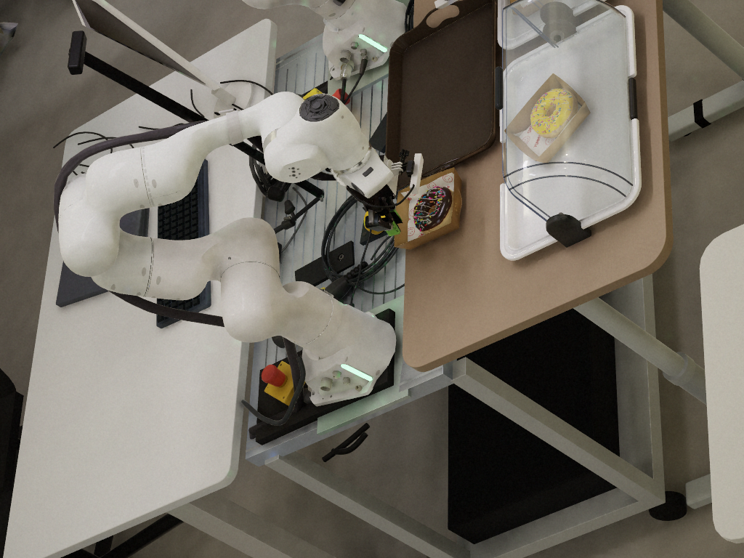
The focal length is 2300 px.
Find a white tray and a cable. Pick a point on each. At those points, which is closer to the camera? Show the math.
White tray: at (561, 143), depth ≈ 394.7 cm
Cable: at (252, 408), depth ≈ 464.8 cm
Compare the depths: 394.7 < 464.8
Closer to the camera: white tray
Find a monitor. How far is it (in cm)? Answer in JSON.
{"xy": [139, 41], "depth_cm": 489.6}
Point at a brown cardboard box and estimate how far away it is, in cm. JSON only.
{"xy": [446, 229], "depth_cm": 428.9}
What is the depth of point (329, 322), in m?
4.357
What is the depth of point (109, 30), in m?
4.844
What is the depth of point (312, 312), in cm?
432.6
